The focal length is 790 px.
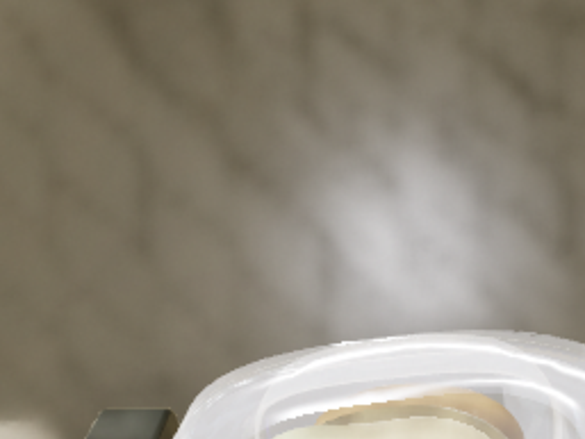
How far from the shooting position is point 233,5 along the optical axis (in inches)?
3.99

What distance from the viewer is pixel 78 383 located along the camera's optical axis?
0.115 m

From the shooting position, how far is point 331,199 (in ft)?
0.343

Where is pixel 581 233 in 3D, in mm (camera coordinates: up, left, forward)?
(-2, -38, 100)

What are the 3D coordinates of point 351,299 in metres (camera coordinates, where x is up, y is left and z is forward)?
(-0.011, -0.008, 0.107)

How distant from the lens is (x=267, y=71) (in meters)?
0.102

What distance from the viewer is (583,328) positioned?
103 mm

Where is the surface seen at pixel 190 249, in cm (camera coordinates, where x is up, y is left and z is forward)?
(-0.4, 1.3, 10.9)

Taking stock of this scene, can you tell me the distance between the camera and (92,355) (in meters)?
0.114

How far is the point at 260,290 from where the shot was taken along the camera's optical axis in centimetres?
10.9

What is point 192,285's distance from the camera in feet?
0.360

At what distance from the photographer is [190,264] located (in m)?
0.109

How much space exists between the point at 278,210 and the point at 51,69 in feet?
0.105
